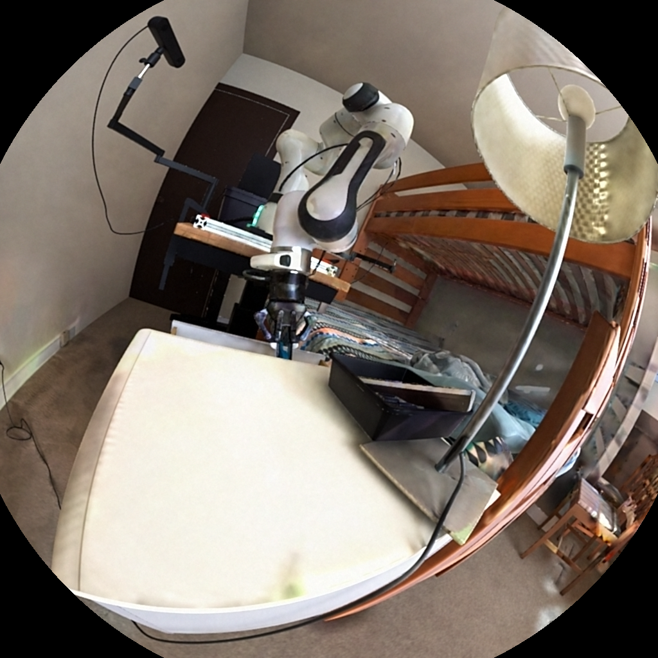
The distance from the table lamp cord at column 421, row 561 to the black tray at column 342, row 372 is 25 cm.
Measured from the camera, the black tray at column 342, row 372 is 34 cm away.
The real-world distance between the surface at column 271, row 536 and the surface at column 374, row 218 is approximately 226 cm.
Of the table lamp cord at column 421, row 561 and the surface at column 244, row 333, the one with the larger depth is the surface at column 244, row 333.
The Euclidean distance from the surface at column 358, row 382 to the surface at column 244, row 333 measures 61 cm.
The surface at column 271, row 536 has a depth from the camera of 13 cm.
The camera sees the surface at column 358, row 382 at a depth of 29 cm.
